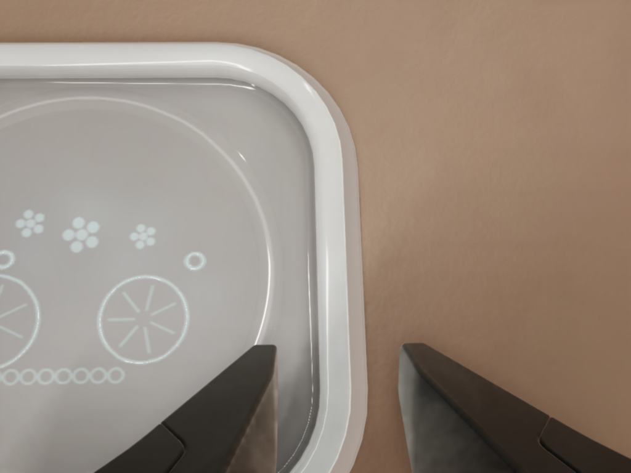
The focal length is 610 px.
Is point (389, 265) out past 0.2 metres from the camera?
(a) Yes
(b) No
(b) No
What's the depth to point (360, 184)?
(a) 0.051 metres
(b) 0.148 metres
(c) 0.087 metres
(b) 0.148 metres
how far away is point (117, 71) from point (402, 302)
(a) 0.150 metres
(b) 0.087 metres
(b) 0.087 metres
